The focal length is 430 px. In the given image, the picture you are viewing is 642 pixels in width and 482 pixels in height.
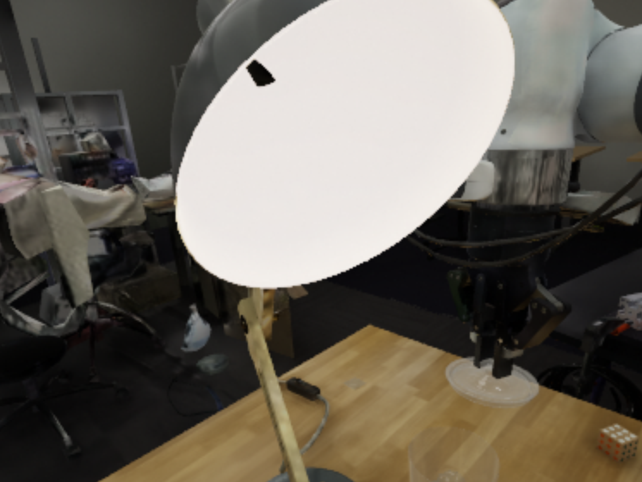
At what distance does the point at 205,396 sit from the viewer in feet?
6.27

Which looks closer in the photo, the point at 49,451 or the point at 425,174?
the point at 425,174

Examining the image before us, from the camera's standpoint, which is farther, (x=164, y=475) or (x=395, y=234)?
(x=164, y=475)

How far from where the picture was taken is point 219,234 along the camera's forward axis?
0.730 feet

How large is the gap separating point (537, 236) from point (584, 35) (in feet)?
0.54

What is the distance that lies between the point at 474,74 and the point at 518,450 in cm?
52.8

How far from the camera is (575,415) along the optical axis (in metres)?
0.62

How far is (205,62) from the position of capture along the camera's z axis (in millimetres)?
149

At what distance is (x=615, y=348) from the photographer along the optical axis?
70.3 cm

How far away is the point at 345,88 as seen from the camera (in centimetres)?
26.0

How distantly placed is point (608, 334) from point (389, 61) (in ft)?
2.33

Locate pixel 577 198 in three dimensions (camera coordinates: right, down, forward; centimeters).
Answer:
(24.3, -3.9, 42.9)

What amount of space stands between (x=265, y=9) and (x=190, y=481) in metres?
0.57

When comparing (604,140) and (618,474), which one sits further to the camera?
(618,474)

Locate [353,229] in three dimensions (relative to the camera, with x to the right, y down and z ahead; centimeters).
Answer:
(1.9, -0.6, 26.8)

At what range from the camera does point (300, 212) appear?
26.9 centimetres

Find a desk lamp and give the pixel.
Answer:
(355, 128)

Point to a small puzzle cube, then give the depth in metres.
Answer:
(623, 446), 0.525 metres

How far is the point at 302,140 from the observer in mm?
272
